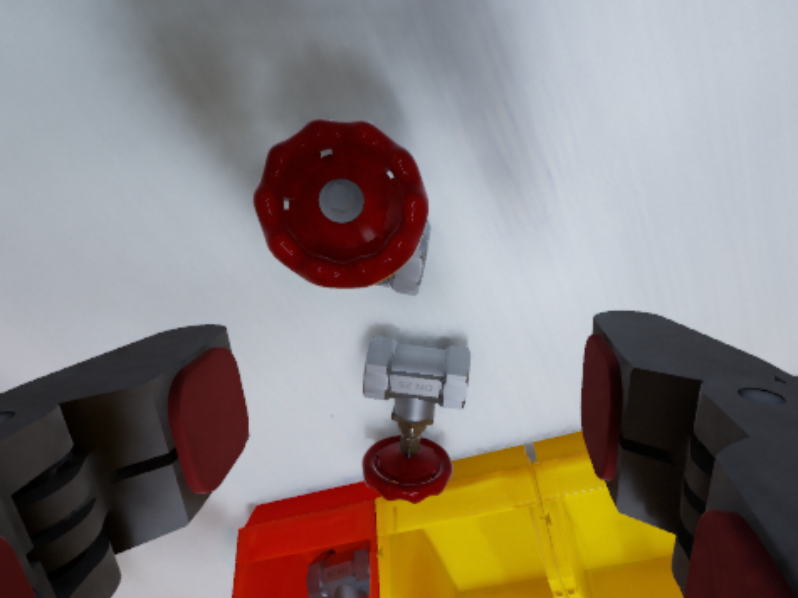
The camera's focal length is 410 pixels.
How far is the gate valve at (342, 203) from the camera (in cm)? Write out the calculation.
True span: about 6.1 cm
Endpoints: (253, 196), (428, 211)
Span in the image = sqrt((428 - 253)^2 + (211 - 196)^2) = 176 px
Depth = focal length * true span / span in the image = 410 * 6.1 / 176 = 14.2 cm
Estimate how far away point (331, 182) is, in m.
0.147
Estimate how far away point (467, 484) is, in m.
0.294
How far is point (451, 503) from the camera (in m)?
0.291
